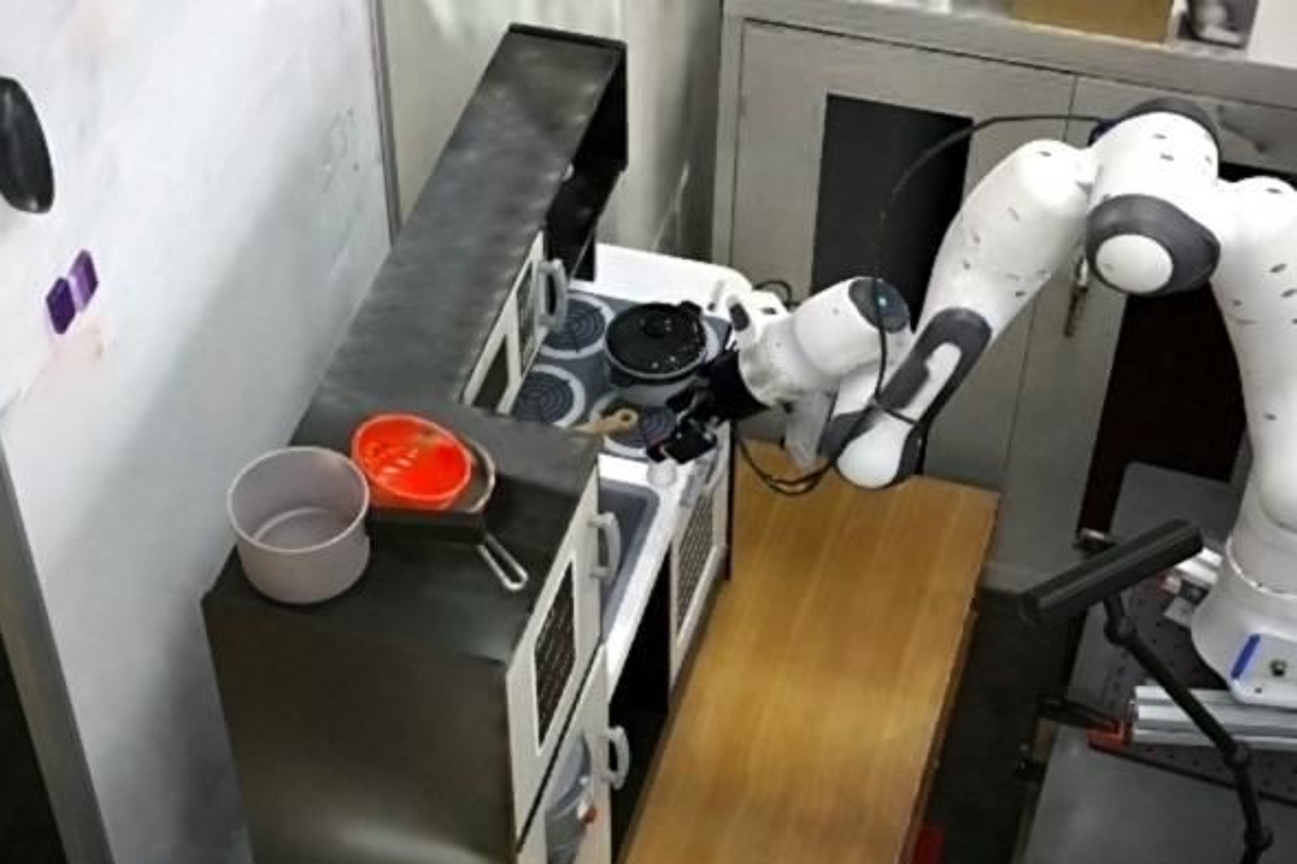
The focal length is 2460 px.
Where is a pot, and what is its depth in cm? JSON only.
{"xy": [302, 489], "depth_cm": 231.0}
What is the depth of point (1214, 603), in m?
2.651
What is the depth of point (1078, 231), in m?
2.350
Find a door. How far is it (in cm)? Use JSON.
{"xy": [537, 660], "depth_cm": 231.6}
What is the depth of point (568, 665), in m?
2.452
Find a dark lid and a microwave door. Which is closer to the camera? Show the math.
Dark lid: pixel (669, 348), depth: about 287.1 cm
Microwave door: pixel (497, 379), depth: about 256.5 cm
Comparison: 256.5 < 287.1
Closer to the camera: microwave door
